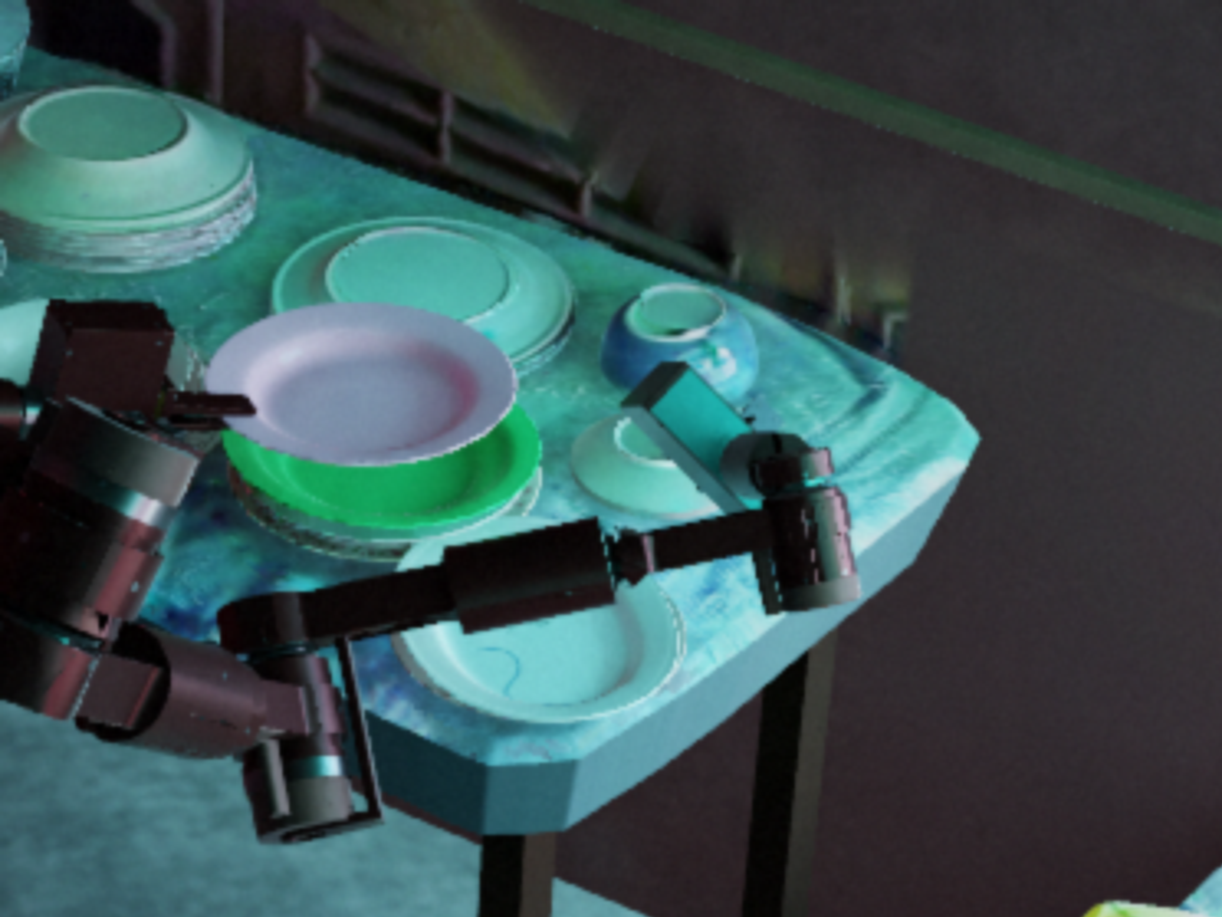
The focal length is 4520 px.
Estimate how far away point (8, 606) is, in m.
2.564
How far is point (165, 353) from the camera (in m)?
3.250
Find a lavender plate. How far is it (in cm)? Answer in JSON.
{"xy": [326, 373], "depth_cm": 343.0}
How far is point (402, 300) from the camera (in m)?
3.623
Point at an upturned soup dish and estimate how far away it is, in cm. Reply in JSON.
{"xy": [116, 162], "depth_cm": 369.0}
